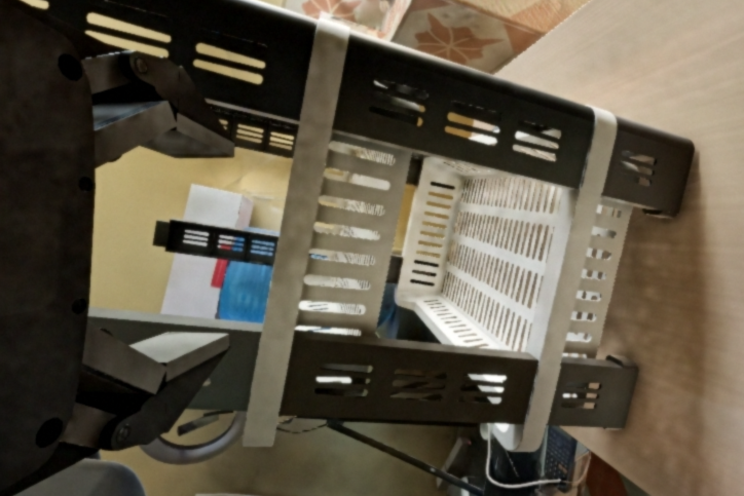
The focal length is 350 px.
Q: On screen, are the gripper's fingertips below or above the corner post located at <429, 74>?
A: The gripper's fingertips appear below the corner post located at <429, 74> in the 2D image.
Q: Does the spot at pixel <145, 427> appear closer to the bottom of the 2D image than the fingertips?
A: Yes.
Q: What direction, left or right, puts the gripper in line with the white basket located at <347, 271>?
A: Right for the white basket located at <347, 271>.
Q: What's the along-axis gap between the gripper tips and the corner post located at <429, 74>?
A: Around 0.069 meters to go.
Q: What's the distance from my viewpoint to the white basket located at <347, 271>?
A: 0.251 meters.
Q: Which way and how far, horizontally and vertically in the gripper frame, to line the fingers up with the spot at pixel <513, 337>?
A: It's 0.203 meters to the right and 0.113 meters down.
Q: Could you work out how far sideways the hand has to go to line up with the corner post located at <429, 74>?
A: 0.098 meters to the right or so.
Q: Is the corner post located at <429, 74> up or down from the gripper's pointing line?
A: Shift up.
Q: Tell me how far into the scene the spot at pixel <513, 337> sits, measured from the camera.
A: Maybe 0.430 meters.
